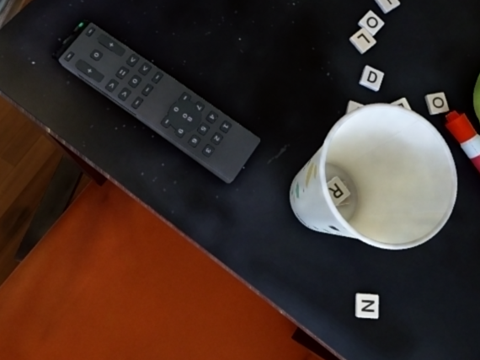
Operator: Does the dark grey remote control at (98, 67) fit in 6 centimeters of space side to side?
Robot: yes
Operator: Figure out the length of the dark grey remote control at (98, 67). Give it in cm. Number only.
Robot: 17.2
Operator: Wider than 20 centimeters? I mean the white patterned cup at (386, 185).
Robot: no
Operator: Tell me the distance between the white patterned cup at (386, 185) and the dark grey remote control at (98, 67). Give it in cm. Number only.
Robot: 24.1
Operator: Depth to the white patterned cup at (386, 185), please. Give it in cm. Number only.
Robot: 32.2
